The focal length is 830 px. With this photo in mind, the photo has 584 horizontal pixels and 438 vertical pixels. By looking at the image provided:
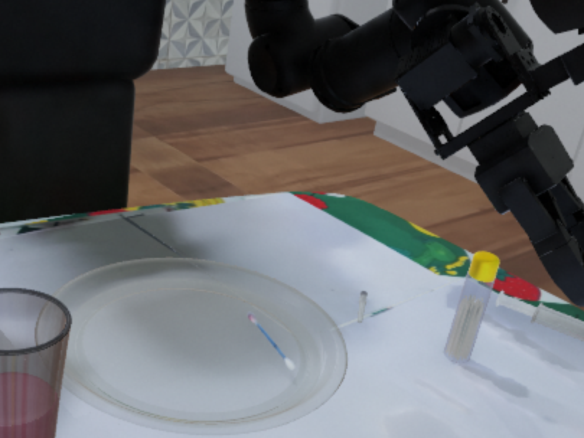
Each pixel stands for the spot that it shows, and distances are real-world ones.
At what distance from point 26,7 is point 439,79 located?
0.39 metres

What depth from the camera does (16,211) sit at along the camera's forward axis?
2.874 feet

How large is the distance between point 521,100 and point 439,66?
0.246 ft

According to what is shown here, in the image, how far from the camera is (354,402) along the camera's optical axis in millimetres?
613

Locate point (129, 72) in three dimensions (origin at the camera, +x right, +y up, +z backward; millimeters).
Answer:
(-173, 155, -894)

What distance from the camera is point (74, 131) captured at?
88.1 cm

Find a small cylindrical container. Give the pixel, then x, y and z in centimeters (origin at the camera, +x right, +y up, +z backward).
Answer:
[472, 300], at (14.2, -6.4, -65.9)

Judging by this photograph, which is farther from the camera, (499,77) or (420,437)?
(499,77)

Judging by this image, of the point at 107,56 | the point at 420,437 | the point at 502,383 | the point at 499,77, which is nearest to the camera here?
the point at 420,437

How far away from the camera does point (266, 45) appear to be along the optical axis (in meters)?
0.97

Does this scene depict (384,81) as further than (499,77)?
Yes

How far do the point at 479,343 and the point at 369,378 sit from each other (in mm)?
127

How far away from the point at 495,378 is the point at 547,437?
0.241 ft

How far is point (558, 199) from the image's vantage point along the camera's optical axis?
747 mm

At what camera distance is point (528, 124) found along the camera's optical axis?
0.73 metres

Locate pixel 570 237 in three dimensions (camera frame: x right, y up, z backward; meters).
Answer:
(0.230, -0.015, -0.700)

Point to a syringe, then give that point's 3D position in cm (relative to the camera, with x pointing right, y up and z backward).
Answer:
[564,326], at (24.3, -9.6, -75.1)

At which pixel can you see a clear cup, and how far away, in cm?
(20, 394), 45.0 cm

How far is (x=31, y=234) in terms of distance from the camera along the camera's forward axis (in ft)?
2.52

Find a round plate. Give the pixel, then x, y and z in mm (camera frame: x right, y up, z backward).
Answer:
[214,381], at (-56, -117, -595)

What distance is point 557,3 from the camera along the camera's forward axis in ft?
1.34
